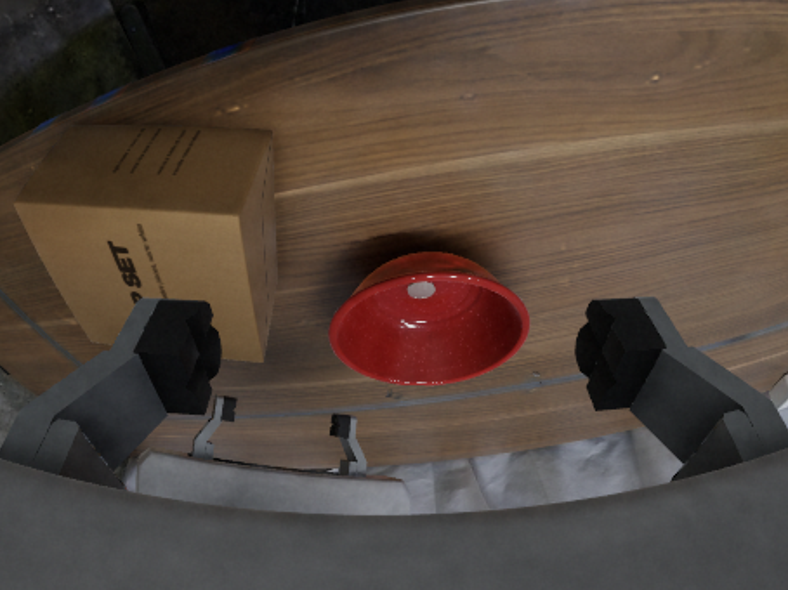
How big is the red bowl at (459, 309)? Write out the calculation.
Physical span ≈ 15.2 cm
Edges: (331, 318), (529, 318)
Span in the image = 529 − 331 = 198 px
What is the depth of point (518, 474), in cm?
73.0
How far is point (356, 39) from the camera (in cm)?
24.9
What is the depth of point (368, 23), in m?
0.242
